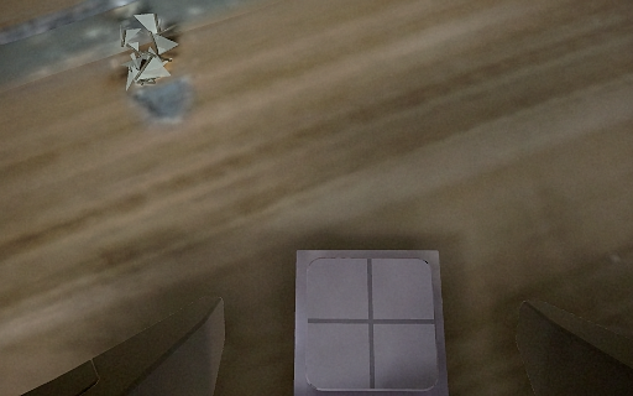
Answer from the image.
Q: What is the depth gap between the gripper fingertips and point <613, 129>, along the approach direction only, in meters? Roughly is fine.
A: 0.04 meters.
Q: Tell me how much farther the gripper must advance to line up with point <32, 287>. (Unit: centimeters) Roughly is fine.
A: 2 centimeters.
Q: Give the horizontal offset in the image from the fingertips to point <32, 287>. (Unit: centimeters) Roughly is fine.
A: 9 centimeters to the left.
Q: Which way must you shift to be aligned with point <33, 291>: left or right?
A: Left.
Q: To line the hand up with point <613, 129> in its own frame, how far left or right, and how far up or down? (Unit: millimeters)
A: 71 millimeters to the right; 35 millimeters up.
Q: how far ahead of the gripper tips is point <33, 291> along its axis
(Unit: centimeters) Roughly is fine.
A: 2 centimeters.
